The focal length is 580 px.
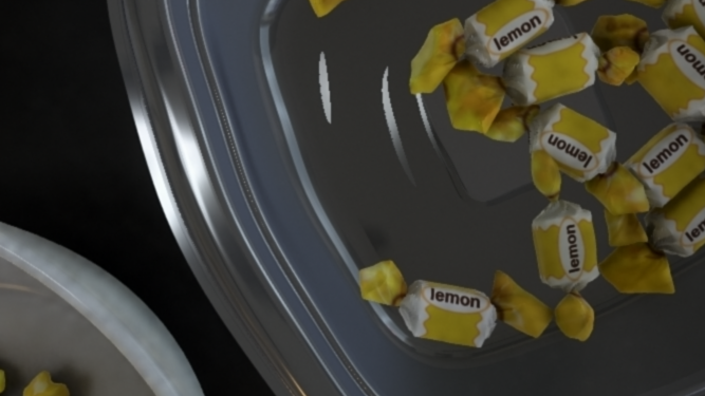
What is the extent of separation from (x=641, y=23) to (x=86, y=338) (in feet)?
0.58

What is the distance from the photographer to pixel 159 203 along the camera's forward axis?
6.66 inches

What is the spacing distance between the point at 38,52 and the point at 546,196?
151 mm

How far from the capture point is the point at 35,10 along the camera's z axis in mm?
166

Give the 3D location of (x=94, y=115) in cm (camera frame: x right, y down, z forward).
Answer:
(-7.5, -2.4, 16.8)

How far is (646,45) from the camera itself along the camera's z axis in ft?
0.53

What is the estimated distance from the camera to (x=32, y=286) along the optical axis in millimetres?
160

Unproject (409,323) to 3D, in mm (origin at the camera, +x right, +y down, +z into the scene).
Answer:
(16, 36, 161)

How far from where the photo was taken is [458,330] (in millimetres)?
159

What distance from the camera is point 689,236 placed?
162 millimetres

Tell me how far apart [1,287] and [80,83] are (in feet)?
0.20

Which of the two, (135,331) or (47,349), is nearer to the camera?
(135,331)

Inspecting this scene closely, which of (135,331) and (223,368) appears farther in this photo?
(223,368)

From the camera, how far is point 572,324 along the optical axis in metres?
0.16

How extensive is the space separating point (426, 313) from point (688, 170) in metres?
0.08

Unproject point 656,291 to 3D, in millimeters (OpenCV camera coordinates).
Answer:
(85, 27, 162)

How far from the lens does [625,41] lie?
16.3 cm

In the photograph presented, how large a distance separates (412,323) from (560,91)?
2.97 inches

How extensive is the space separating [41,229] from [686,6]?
0.623 feet

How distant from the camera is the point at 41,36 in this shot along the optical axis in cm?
16.6

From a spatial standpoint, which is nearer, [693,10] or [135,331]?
[135,331]
